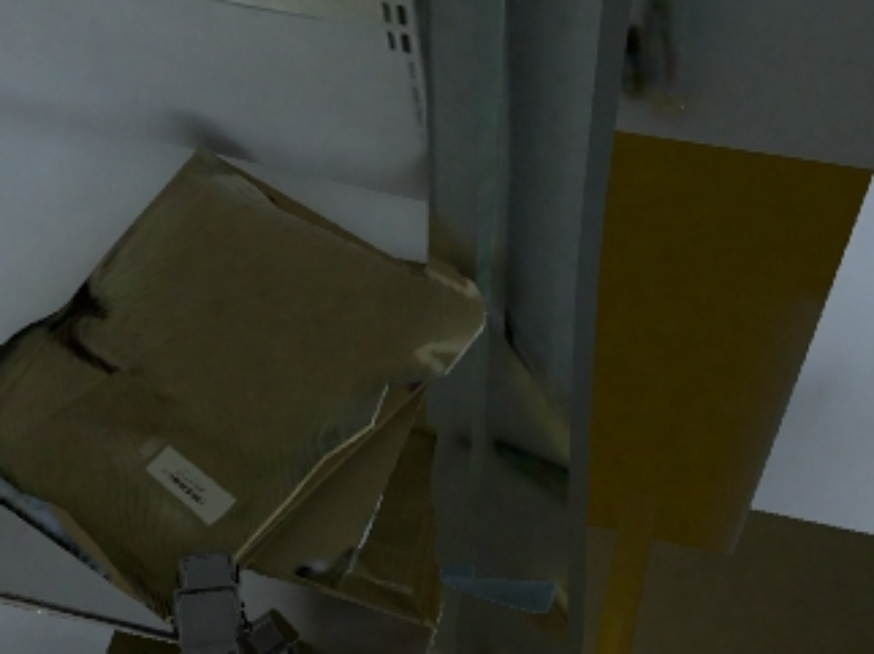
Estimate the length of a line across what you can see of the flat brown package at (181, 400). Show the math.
Physical span ≈ 25.6 cm
Edges: (68, 514), (343, 239)
Span in pixels = √((343 − 68)² + (514 − 239)²) = 389 px
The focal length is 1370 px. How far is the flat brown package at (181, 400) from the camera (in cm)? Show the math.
Depth = focal length × physical span ÷ span in pixels = 1370 × 25.6 ÷ 389 = 90.2 cm
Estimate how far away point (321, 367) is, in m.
0.893
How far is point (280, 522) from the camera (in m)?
0.875
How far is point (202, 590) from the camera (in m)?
0.774
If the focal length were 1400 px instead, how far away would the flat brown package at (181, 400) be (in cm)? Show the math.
Depth = focal length × physical span ÷ span in pixels = 1400 × 25.6 ÷ 389 = 92.1 cm
